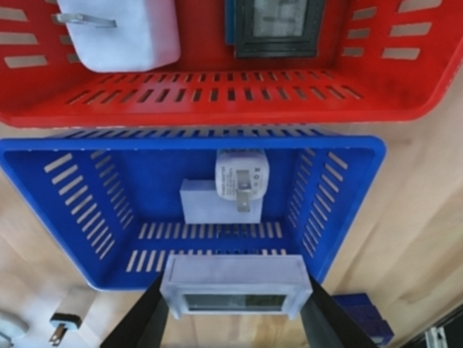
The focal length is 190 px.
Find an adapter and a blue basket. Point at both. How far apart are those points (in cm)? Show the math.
Adapter: pixel (244, 181), depth ≈ 9.4 cm
Blue basket: pixel (152, 185), depth ≈ 15.1 cm
Difference across the image ≈ 6.7 cm
Depth difference = 15.1 - 9.4 = 5.7 cm
Straight-line distance = √(difference across the image² + depth difference²) = √(6.7² + 5.7²) = 8.8 cm
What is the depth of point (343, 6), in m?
0.093
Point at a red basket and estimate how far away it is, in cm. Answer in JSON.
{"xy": [41, 95], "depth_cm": 7.8}
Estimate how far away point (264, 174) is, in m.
0.104
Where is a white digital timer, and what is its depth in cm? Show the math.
Location: (276, 287)
Edge pixels: (160, 286), (311, 287)
Span in the image = √((311 - 160)² + (287 - 286)²) = 151 px
Real span ≈ 5.8 cm
Depth = focal length × real span / span in the image = 190 × 5.8 / 151 = 7.3 cm
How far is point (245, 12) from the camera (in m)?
0.072
